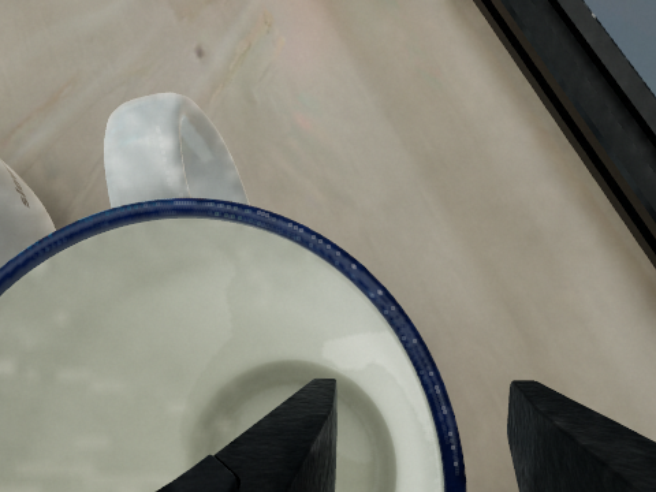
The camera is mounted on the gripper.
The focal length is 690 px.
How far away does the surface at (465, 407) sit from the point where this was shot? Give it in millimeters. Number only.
192
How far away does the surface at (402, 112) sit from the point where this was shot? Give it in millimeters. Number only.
220
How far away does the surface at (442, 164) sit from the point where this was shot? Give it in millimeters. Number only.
213
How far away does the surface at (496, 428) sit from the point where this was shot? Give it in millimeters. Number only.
189
